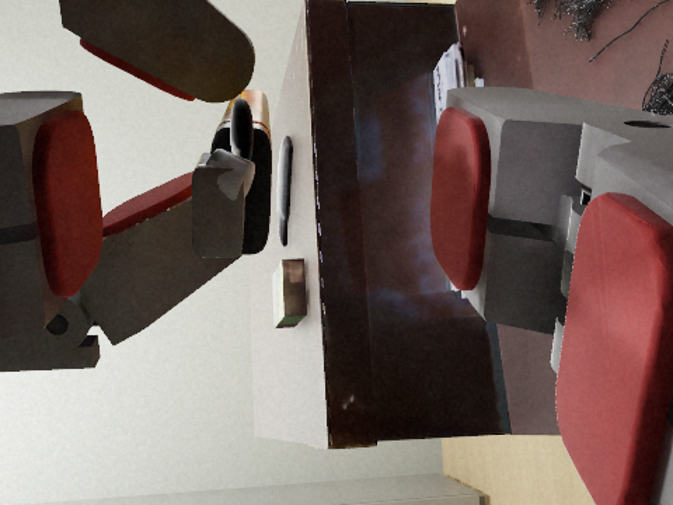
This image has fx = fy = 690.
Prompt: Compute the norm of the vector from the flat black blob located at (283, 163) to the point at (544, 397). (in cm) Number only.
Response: 39.6

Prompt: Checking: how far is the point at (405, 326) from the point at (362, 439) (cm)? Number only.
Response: 11.0

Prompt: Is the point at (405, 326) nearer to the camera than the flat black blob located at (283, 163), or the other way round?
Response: point at (405, 326)

